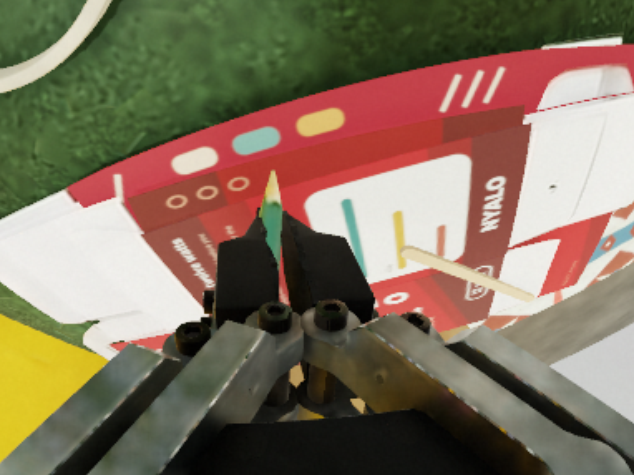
The gripper must shift which way to line up with the narrow beige wooden stick, left or right? Tell me briefly. Should be right.
how far ahead of the gripper tips is the narrow beige wooden stick along its axis
[cm] Tell me briefly. That'd be 1.2 cm.
How much do I need to move up or down, in my own frame, to center the gripper on the narrow beige wooden stick (cm)? Tell me briefly. Jog 3.4 cm down.
